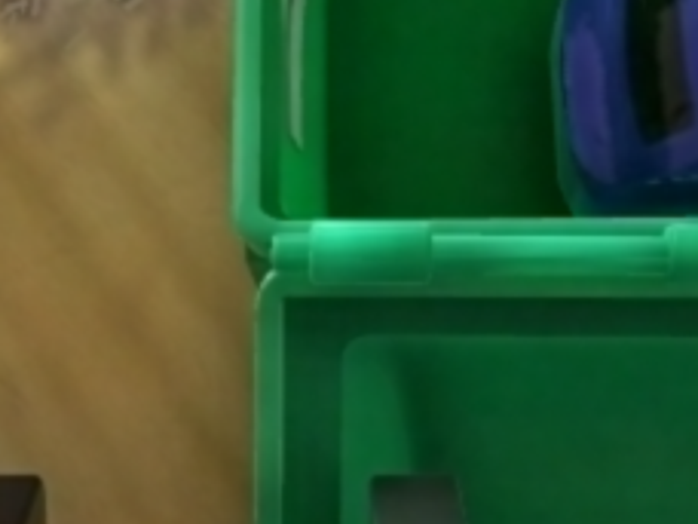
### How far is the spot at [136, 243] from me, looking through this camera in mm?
207 millimeters

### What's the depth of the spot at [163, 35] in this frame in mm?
216 millimeters

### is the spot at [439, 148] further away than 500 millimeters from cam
No

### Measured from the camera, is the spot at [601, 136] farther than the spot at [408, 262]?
Yes

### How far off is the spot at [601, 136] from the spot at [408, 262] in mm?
60 millimeters

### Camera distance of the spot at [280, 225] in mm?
142 millimeters

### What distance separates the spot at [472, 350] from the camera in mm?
169 millimeters

